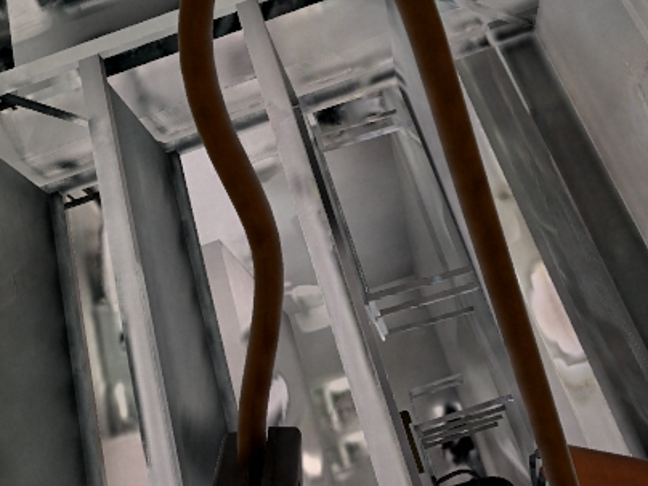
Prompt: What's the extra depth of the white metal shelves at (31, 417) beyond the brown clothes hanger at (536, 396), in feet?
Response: It's 5.5ft deeper.

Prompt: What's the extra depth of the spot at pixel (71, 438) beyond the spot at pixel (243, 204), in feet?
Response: It's 6.1ft deeper.

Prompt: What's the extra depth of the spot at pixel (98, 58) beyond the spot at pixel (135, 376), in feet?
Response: It's 1.0ft deeper.

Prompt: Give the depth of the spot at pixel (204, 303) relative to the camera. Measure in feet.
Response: Its depth is about 6.9ft.

